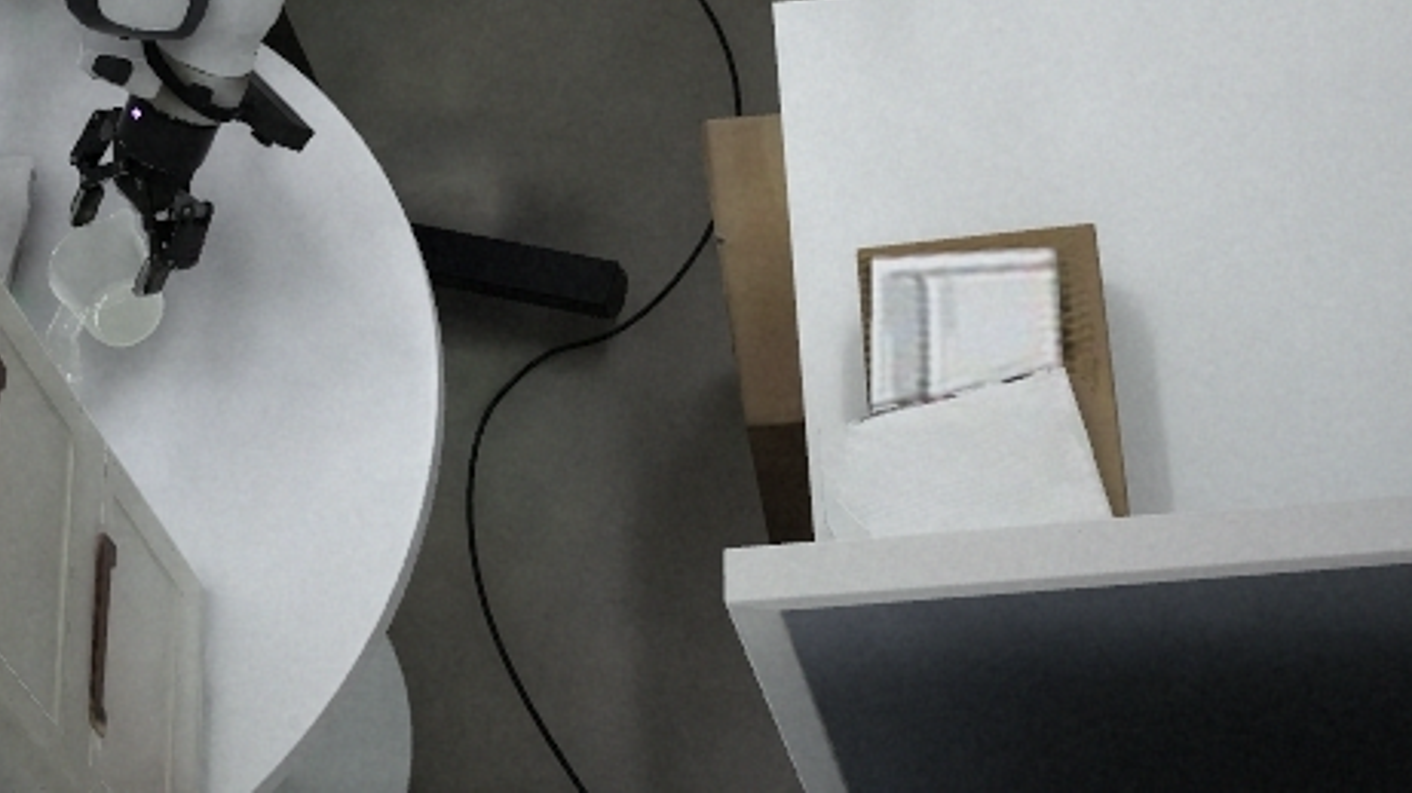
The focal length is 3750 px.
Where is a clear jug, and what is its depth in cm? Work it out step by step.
Position in the image: (96, 261)
Edge pixels: (71, 233), (115, 345)
Span in pixels = √((115 − 71)² + (345 − 233)²) = 120 px
Physical span ≈ 9.9 cm
Depth = focal length × physical span / span in pixels = 3750 × 9.9 / 120 = 309.4 cm
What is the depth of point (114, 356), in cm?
305.4
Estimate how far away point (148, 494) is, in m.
2.98
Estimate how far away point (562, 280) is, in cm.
374.9
